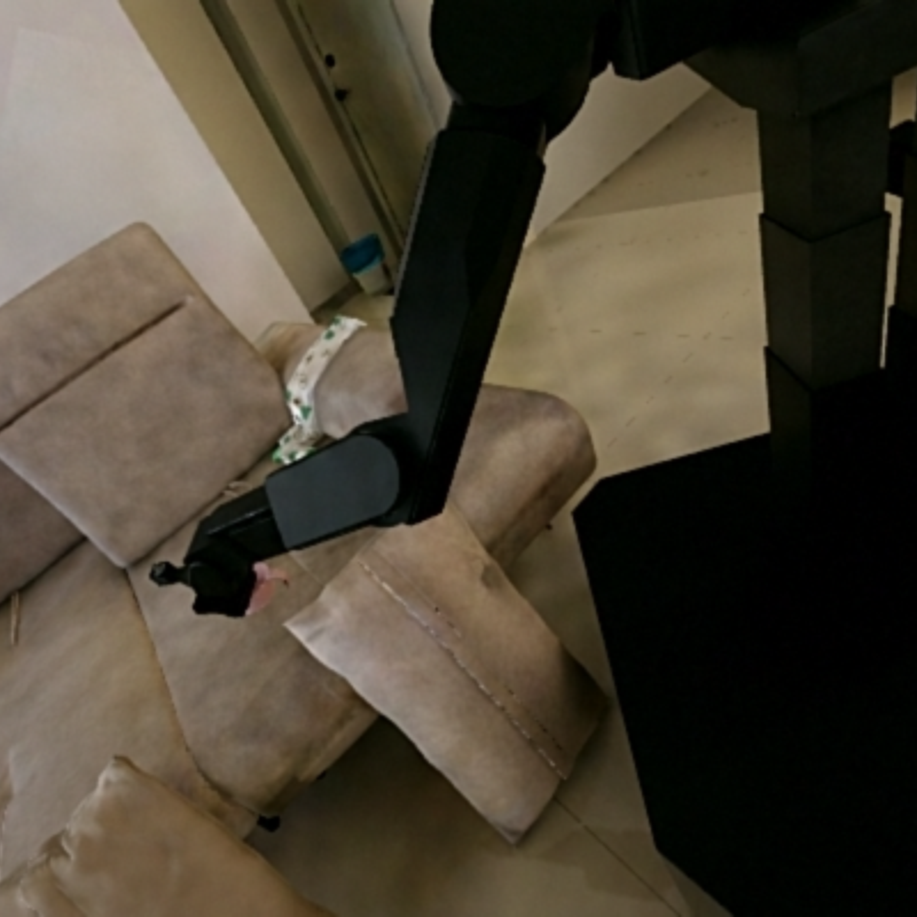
Input: Quick check: width of the beige pillow at (535, 700)? I need it in metres. Round it.
Output: About 0.25 m
